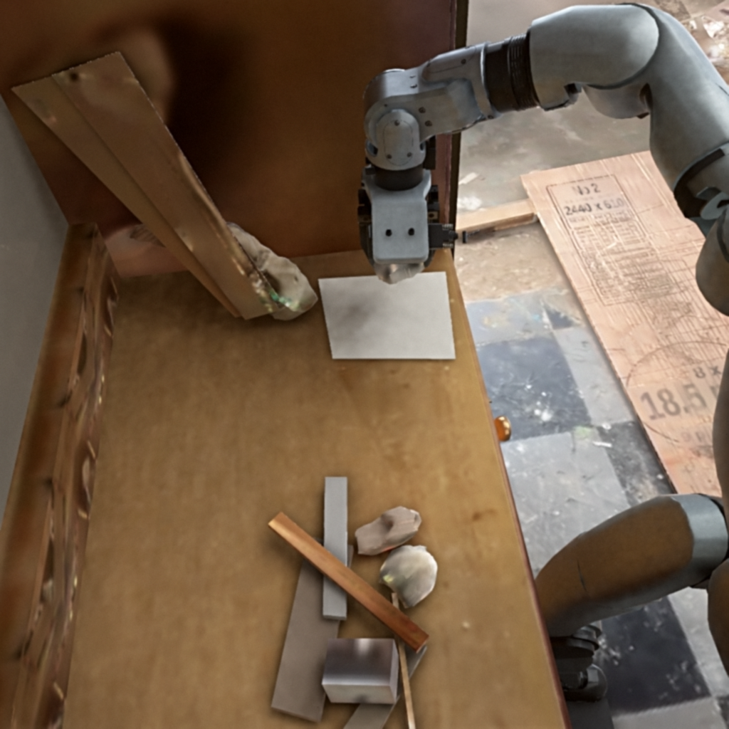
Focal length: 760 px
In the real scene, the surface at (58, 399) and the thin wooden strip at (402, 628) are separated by 36 centimeters, point to point.
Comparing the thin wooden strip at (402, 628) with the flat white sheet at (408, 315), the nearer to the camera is the thin wooden strip.
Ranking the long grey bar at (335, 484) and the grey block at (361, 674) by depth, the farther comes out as the long grey bar.
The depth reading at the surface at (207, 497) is 71 centimeters.
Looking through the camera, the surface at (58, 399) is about 68 centimeters away.
